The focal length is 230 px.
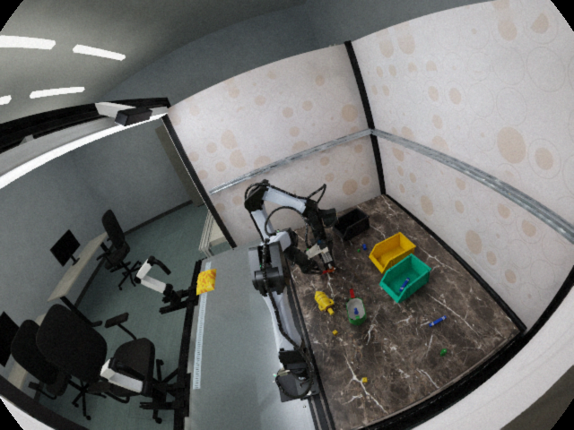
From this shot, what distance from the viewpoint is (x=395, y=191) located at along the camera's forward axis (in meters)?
1.302

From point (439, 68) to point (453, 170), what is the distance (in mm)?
388

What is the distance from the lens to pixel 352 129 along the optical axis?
1.246 metres

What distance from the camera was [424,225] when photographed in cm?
108.6

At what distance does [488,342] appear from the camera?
485 mm

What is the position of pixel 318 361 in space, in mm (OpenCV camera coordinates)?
(111, 510, 702)

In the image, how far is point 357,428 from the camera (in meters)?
0.459

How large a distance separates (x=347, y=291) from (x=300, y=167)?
727 millimetres

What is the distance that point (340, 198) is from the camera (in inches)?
57.07

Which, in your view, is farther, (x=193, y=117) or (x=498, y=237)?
(x=193, y=117)

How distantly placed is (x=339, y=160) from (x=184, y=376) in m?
1.375

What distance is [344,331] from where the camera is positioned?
77.0cm

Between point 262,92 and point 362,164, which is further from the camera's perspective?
point 362,164

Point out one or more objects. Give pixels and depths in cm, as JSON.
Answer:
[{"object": "green storage bin", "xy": [395, 283], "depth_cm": 85.4}, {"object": "black storage bin", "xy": [352, 218], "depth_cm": 125.9}]

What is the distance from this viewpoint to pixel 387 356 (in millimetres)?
624

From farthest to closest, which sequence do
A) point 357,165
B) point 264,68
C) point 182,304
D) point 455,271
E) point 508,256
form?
point 357,165 → point 182,304 → point 264,68 → point 455,271 → point 508,256

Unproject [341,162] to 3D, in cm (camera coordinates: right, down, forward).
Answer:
(31.9, -30.9, 133.4)

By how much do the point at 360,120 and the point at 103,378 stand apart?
176.2cm
